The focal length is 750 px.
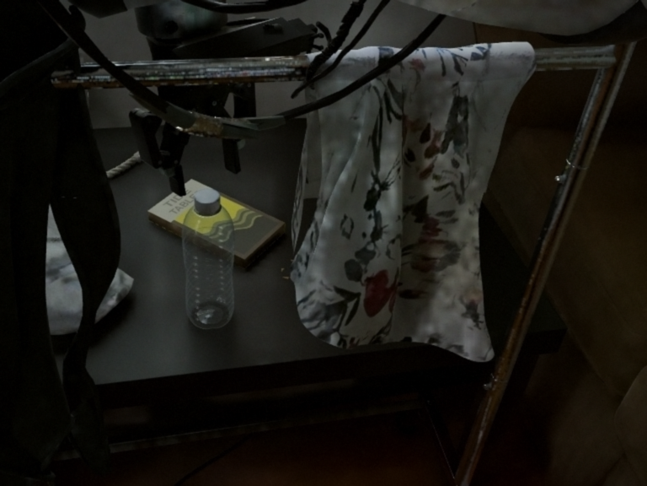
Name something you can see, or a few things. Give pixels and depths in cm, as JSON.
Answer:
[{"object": "clothes rack", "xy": [590, 58], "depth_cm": 69.9}, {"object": "white patterned cloth", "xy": [416, 162], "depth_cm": 73.0}, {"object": "water bottle", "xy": [200, 253], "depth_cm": 87.0}]

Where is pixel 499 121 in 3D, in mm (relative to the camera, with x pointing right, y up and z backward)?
(165, 114, -705)

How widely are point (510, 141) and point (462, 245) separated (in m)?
0.68

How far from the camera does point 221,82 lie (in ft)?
2.08

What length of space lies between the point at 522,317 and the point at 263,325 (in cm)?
32.8

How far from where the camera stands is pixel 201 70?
0.62 metres

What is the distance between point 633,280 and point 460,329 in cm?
41.8

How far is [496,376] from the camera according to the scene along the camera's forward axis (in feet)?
3.32

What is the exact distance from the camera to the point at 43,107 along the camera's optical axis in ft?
1.97

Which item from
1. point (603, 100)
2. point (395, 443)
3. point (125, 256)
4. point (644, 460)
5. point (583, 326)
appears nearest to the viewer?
point (603, 100)

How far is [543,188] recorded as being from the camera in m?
1.26

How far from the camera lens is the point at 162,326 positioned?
3.142 ft

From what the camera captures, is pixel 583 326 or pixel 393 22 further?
pixel 393 22

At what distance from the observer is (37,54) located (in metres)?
0.58

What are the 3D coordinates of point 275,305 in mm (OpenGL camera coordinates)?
(-64, -83, -1003)

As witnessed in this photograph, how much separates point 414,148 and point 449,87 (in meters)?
0.07

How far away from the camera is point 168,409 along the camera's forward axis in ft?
3.74

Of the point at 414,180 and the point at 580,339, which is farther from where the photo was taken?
the point at 580,339
